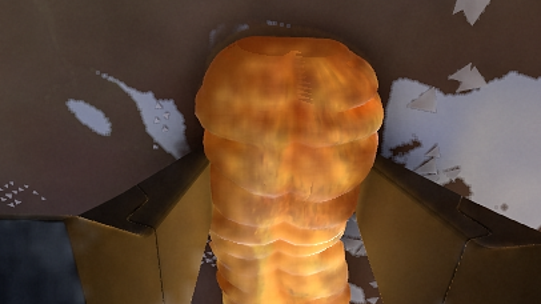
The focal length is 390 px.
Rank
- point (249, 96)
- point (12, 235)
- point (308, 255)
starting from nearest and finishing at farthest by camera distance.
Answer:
point (12, 235) → point (249, 96) → point (308, 255)

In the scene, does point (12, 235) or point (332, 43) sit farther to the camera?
point (332, 43)

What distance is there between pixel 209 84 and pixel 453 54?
5.3 cm

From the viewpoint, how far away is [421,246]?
7.3cm

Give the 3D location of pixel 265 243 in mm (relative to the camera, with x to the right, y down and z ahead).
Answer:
(-1, 26, 107)

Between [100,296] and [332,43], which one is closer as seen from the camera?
[100,296]

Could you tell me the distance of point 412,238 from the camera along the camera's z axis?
0.077m

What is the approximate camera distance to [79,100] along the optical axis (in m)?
0.093

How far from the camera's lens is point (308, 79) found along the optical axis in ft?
0.255

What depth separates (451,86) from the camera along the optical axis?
92mm

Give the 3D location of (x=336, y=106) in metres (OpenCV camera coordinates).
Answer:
(0.013, -0.009, 0.078)

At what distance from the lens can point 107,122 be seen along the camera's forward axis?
0.096m

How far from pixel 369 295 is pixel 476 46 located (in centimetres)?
9.7

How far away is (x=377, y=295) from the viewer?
0.147 metres

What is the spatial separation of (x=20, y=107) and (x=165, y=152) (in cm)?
3.7

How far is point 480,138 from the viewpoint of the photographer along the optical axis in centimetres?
10.2

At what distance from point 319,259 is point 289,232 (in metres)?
0.018
